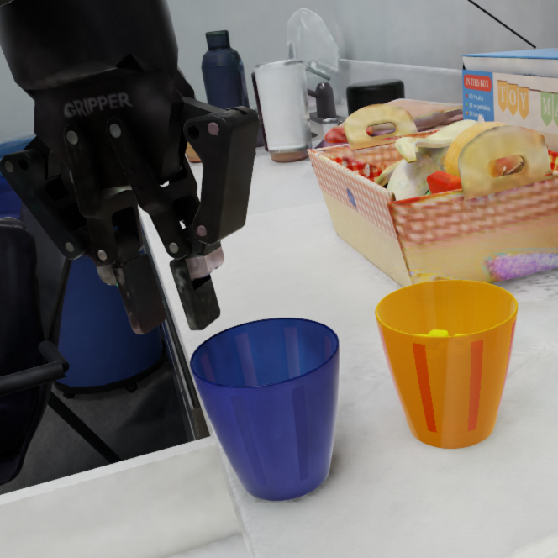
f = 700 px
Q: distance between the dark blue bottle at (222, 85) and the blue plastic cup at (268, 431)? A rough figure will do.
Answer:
Around 100cm.
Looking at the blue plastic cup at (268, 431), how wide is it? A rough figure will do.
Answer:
It measures about 7cm.
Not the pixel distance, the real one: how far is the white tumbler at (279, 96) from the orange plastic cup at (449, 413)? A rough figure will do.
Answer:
Approximately 89cm.
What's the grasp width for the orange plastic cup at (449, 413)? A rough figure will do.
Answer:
About 7cm across.
